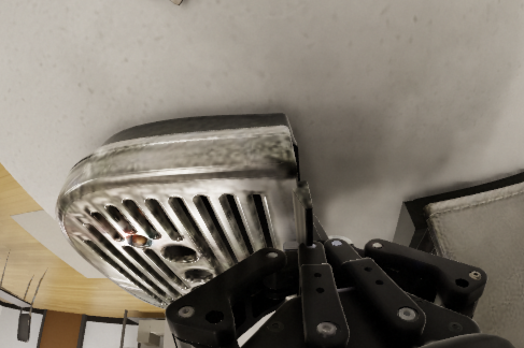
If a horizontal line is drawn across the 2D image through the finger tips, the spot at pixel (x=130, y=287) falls below it.
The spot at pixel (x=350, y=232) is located 7 centimeters from the end effector's fingertips.
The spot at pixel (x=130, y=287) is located 13 centimeters from the end effector's fingertips.
